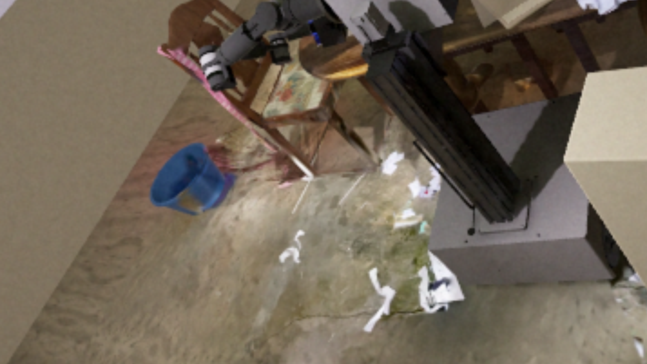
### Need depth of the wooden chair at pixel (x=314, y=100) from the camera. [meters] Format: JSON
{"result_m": 2.8}

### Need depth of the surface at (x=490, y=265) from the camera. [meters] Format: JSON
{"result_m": 2.1}

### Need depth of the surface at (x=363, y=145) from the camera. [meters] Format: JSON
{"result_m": 3.0}

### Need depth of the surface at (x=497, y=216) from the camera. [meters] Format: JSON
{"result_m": 2.0}

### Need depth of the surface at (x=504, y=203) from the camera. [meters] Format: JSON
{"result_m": 2.0}

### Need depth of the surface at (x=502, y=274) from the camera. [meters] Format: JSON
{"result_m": 2.1}

